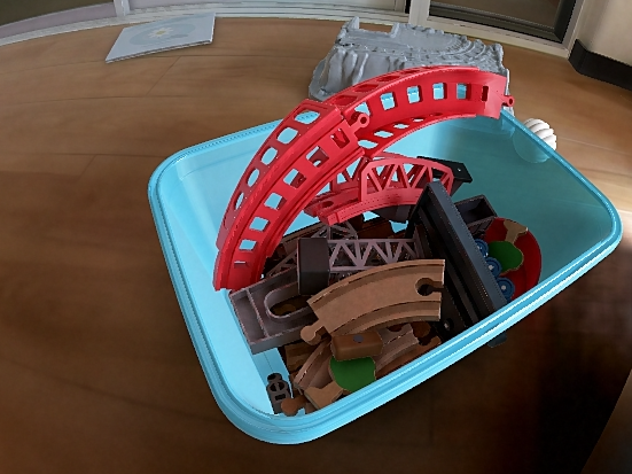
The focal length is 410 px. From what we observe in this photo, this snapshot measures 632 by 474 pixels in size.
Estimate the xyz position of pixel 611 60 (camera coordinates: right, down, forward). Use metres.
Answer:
(0.648, -0.400, 0.676)

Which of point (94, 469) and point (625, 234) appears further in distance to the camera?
point (625, 234)

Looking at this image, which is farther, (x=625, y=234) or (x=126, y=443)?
(x=625, y=234)

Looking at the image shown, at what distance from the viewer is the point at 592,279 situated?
1.245ft

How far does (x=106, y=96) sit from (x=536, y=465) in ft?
2.574

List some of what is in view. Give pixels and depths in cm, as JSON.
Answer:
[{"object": "white door track", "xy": [232, 10], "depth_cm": 87.0}, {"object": "pale blue picture book", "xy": [176, 32], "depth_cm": 77.2}, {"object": "short red bridge", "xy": [346, 193], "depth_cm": 33.0}, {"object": "grey bridge support", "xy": [258, 313], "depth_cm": 29.4}, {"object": "curved wooden track", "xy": [366, 311], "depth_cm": 26.4}, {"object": "grey lattice tower", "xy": [317, 257], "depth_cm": 28.6}]

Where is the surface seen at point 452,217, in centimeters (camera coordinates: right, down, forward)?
(9.5, -1.4, 27.2)

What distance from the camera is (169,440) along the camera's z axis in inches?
11.22

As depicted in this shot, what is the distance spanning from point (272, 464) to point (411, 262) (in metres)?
0.184

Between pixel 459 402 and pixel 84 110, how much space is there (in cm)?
69.0

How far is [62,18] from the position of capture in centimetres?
91.6

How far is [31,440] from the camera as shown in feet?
0.890

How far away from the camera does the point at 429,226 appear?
0.306 m

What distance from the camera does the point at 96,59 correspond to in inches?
29.03

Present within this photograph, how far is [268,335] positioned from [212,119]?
0.382 metres

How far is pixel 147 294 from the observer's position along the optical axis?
0.373m

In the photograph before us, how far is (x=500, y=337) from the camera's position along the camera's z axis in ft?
0.808
